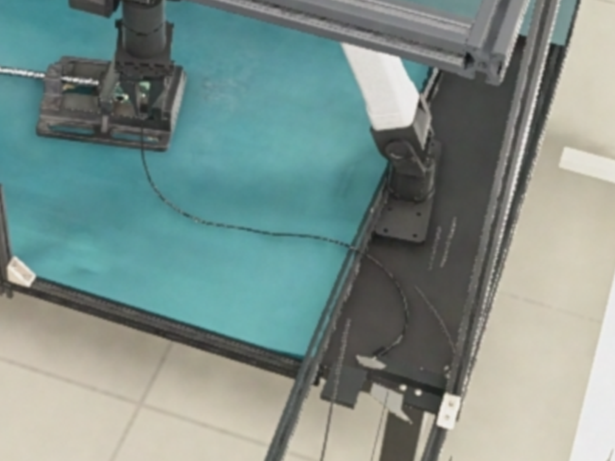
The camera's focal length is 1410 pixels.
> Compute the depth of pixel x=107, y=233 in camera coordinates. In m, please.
1.90
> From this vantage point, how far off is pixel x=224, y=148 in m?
2.02
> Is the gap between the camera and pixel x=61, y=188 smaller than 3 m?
Yes.
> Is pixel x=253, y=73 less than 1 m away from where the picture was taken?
No.
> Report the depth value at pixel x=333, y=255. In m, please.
1.89
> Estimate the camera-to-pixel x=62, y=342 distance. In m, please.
2.68
